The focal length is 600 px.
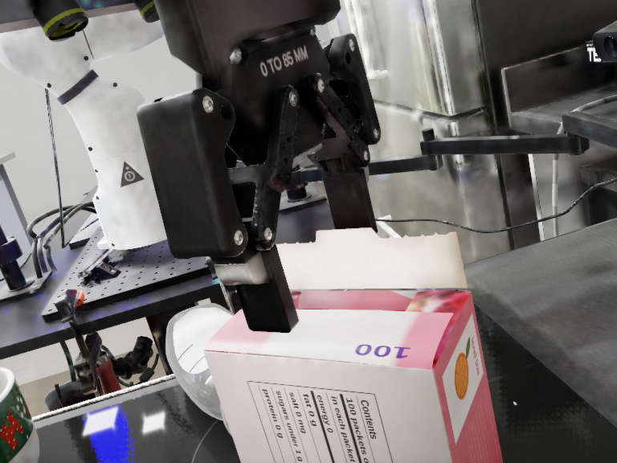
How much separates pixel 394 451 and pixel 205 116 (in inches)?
6.59

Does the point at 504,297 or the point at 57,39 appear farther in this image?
the point at 504,297

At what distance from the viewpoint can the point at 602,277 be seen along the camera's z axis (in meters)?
0.589

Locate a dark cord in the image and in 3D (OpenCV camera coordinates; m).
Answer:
(37, 264), at (-0.460, 0.055, 1.009)

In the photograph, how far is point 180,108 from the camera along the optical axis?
20.0 cm

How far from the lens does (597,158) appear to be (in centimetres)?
144.2

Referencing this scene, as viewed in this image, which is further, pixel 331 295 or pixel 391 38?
pixel 391 38

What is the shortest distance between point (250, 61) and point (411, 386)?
145 mm

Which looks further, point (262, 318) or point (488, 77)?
point (488, 77)

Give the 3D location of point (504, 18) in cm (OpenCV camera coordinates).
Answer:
(43.5, -47.3, 135.9)

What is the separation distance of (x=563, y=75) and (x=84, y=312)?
1146 mm

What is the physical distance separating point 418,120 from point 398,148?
0.897 feet

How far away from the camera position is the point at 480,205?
1.467 m

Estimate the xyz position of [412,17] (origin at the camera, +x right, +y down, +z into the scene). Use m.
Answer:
(0.245, -0.505, 1.431)

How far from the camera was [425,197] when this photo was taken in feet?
5.739

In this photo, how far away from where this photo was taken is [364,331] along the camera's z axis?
0.272 m

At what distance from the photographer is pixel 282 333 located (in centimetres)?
29.1

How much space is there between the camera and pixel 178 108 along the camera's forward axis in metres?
0.200
